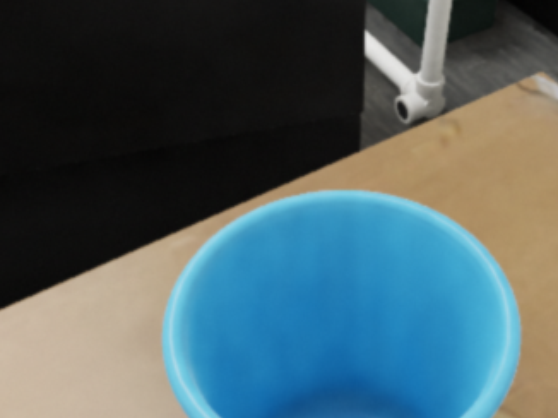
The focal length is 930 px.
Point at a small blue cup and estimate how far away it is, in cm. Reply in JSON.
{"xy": [291, 341], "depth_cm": 24.8}
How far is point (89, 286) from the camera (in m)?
0.30
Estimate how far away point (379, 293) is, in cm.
24.2
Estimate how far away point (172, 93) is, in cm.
69.2
